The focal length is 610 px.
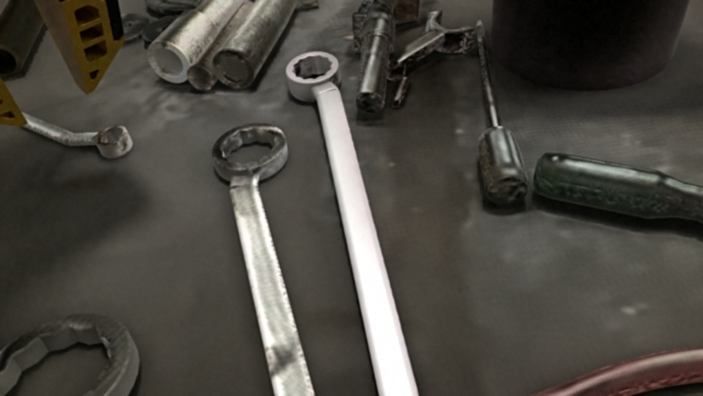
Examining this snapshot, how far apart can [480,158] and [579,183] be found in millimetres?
52

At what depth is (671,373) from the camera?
22.9 cm

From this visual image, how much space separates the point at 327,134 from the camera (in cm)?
35.0

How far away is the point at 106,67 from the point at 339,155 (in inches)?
5.03

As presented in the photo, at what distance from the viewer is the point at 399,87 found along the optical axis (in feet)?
1.28

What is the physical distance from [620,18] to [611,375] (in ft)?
0.68

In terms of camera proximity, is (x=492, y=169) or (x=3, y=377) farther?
(x=492, y=169)

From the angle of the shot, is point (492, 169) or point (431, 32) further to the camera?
point (431, 32)

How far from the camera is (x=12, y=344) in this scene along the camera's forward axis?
0.27m

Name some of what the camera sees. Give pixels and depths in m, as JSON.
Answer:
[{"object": "long steel ring spanner", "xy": [364, 245], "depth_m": 0.290}, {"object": "small spanner", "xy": [116, 137], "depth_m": 0.388}, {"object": "loose steel spanner", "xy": [267, 280], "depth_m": 0.289}, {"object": "steel pin", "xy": [263, 14], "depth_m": 0.436}, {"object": "thin screwdriver", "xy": [501, 185], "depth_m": 0.301}]

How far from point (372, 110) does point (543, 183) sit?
0.389 ft

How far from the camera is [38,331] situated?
0.27 metres

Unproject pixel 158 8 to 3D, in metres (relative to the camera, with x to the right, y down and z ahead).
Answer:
(-0.159, -0.156, 0.503)

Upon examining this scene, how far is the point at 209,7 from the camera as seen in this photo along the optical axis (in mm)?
452

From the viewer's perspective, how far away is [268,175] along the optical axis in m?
0.35

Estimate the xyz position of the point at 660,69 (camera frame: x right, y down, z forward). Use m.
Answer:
(0.191, -0.079, 0.379)

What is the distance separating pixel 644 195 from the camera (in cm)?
28.3

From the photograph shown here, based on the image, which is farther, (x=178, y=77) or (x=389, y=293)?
(x=178, y=77)
